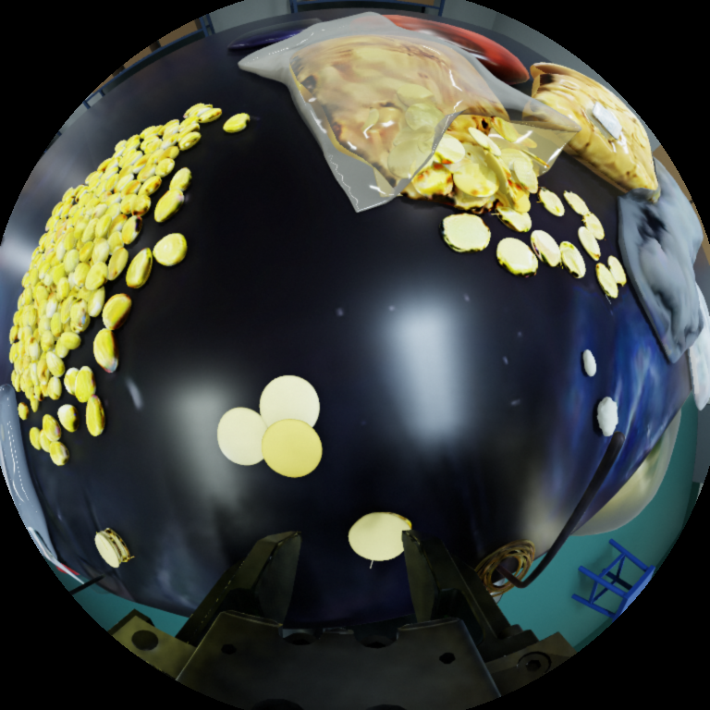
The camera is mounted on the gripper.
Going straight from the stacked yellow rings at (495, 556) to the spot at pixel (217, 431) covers 19.1 cm.
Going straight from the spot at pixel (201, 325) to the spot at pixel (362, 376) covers 10.3 cm.
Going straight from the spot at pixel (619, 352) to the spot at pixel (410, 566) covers 23.7 cm.
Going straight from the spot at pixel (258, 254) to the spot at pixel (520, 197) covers 20.3 cm.
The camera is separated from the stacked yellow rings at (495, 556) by 11.2 cm.
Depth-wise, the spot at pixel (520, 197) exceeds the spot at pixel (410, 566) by 8.0 cm.
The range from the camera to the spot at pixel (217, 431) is 12.6 cm.
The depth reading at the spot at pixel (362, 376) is 13.4 cm.
